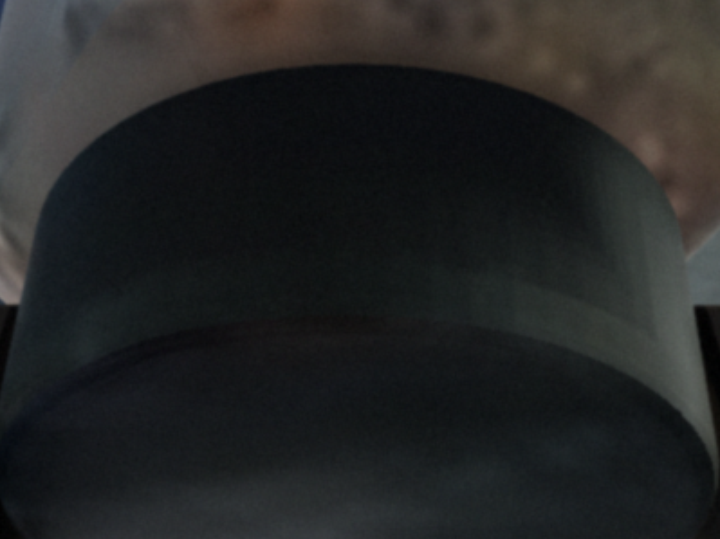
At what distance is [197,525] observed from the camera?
13.3 cm

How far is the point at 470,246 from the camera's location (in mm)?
111

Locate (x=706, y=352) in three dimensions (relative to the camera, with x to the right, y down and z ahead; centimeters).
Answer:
(3.0, 0.7, 13.4)

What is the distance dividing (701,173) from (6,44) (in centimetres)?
7.0

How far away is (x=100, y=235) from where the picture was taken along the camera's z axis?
0.12m

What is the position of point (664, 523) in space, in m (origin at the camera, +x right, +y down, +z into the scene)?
(0.026, 0.022, 0.132)

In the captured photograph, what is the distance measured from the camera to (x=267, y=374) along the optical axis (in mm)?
112

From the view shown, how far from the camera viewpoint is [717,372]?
0.431 ft

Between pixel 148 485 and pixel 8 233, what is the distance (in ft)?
0.11

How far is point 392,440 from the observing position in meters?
0.12

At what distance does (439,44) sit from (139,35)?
0.081ft

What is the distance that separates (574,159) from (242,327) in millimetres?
31

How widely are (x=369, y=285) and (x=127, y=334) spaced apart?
1.8cm

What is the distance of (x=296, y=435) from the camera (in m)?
0.12

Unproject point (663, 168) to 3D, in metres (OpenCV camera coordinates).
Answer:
(0.027, -0.009, 0.135)

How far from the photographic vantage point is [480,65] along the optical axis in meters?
0.12

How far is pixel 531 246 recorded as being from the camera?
0.11 metres

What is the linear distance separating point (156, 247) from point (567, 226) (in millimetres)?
31
